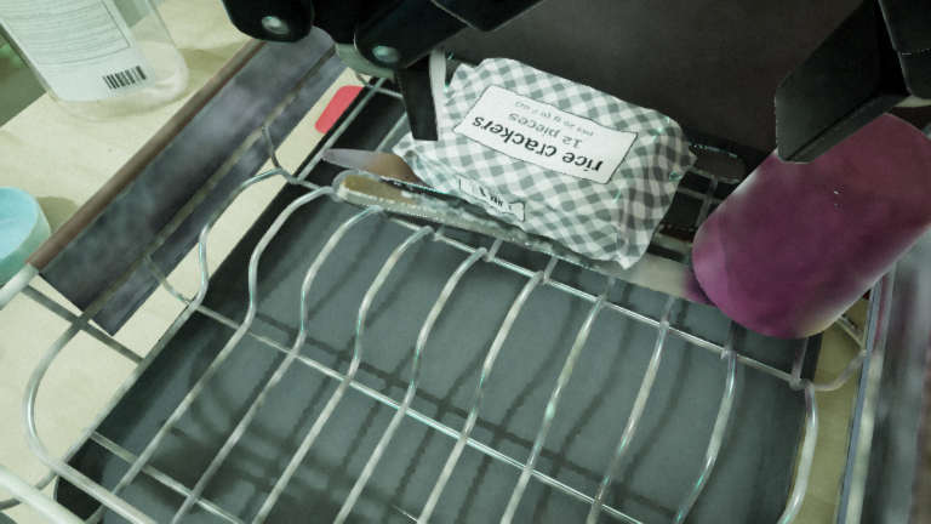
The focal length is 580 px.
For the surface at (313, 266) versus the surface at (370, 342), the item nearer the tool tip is the surface at (313, 266).
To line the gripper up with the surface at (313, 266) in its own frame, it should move 10.7 cm left and 1.1 cm down.
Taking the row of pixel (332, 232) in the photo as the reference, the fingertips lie above it.
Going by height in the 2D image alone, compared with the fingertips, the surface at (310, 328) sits lower.
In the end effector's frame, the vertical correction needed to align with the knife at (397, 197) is 3.8 cm up.
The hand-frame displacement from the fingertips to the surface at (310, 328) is 12.4 cm left, 3.1 cm down and 17.2 cm forward.
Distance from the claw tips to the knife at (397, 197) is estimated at 17.1 cm.
